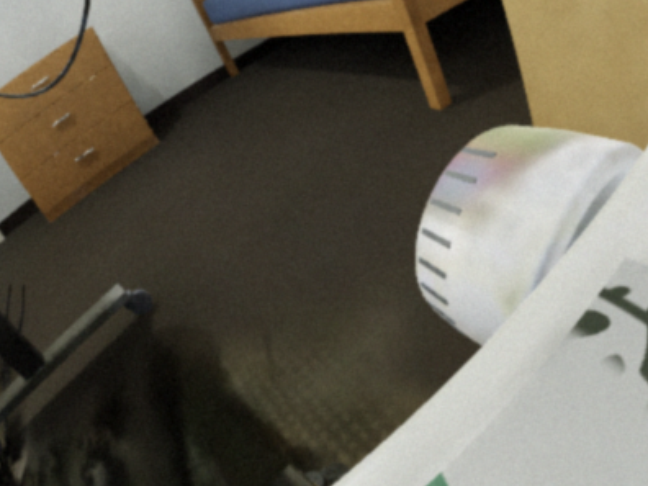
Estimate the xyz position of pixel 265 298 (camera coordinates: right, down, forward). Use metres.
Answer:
(-0.138, 0.133, 1.116)

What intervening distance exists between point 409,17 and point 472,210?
1.360 metres

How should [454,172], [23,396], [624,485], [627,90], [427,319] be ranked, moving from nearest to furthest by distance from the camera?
[624,485] → [454,172] → [627,90] → [427,319] → [23,396]

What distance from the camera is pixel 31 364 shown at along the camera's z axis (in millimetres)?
1071

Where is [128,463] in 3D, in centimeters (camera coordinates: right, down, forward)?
(-41.9, 47.7, 88.1)

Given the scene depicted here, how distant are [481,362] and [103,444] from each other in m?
1.129

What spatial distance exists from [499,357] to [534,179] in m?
0.041

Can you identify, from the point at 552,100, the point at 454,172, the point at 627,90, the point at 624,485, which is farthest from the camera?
the point at 552,100

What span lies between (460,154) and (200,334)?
1.089m

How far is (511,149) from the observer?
0.097 metres

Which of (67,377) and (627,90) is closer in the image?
(627,90)

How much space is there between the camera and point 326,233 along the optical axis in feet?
3.979

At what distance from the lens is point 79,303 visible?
1509 mm

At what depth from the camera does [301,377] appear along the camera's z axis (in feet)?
2.916

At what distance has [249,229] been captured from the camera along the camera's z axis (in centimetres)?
139.0

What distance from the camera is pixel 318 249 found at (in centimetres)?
117.5

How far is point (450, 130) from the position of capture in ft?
4.389

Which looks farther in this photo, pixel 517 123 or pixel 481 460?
pixel 517 123

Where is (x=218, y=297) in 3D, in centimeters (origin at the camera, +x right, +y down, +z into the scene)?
(-27.3, 14.2, 120.1)

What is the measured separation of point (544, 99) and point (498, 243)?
0.644 meters

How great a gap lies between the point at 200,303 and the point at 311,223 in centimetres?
36.8

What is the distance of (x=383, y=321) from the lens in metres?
0.908

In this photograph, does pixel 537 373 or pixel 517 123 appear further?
pixel 517 123
